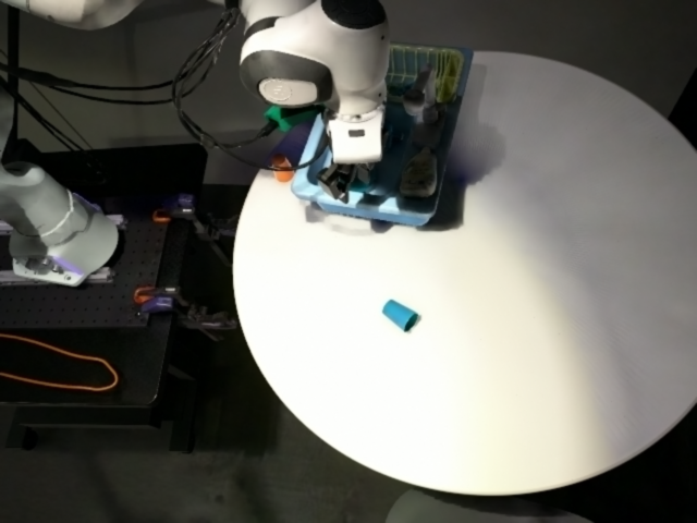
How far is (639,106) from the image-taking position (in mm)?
1074

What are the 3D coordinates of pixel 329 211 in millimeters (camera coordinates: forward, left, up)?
(1081, 38, 98)

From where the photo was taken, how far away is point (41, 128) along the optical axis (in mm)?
2248

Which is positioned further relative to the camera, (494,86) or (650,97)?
(650,97)

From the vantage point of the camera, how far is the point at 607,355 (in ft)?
2.889

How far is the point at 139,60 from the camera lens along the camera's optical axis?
71.22 inches

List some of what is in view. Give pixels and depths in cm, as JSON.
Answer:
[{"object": "blue cup", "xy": [400, 318], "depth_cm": 92.4}, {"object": "grey toy faucet", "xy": [413, 106], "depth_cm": 79.9}, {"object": "yellow green basket", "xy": [448, 90], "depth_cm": 108.2}]

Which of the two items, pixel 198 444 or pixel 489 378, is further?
pixel 198 444

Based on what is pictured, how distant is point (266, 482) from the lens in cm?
187.8

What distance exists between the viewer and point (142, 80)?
1.896m

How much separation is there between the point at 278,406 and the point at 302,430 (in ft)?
0.416

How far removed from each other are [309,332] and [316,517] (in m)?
1.098

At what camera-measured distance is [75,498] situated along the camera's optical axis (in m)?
1.953

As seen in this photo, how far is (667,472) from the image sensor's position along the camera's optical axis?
1709mm

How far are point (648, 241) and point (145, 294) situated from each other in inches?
36.94

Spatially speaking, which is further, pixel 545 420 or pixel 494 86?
pixel 494 86

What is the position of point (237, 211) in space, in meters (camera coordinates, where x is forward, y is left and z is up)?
(2.385, 0.485, 0.217)

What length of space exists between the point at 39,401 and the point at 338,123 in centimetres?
80.6
